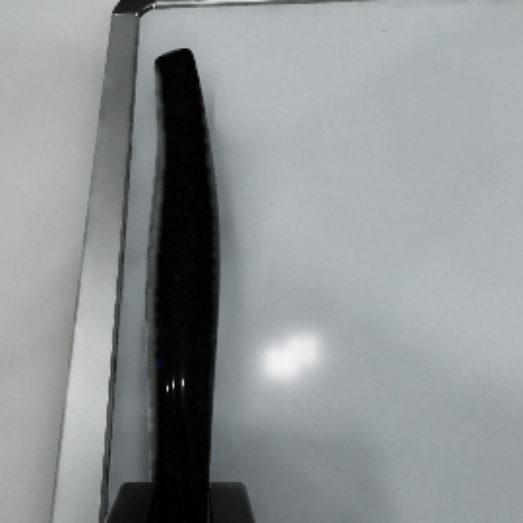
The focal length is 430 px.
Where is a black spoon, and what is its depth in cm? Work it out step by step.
Position in the image: (188, 405)
Edge pixels: (147, 381), (214, 382)
Span in the image = √((214 - 147)² + (382 - 381)²) = 67 px
Real span ≈ 1.5 cm
Distance from the camera = focal length × real span / span in the image = 430 × 1.5 / 67 = 9.6 cm
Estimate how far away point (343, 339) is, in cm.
12.1
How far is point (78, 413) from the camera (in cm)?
11.0
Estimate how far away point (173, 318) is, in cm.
9.9
